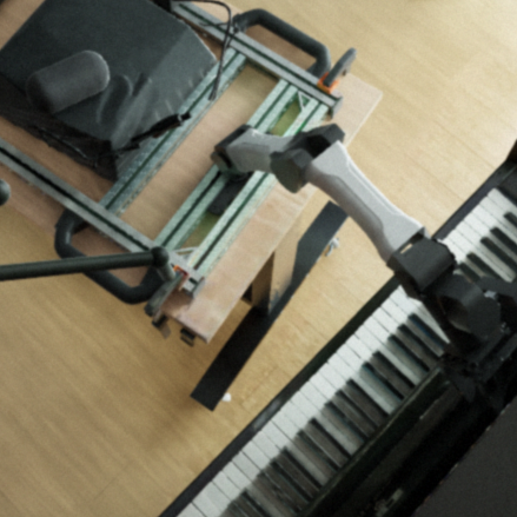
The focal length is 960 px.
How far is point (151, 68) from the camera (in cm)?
176.3
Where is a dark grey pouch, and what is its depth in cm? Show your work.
Pixel: (80, 77)
Opposite edges: (28, 100), (105, 64)
Size in the image = sqrt((105 - 28)^2 + (100 - 64)^2) = 85 px
Actual size ≈ 14.4 cm
Distance = focal length * actual size / size in the image = 960 * 14.4 / 85 = 162.6 cm
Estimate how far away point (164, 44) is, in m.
1.814
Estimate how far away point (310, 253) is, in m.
2.446
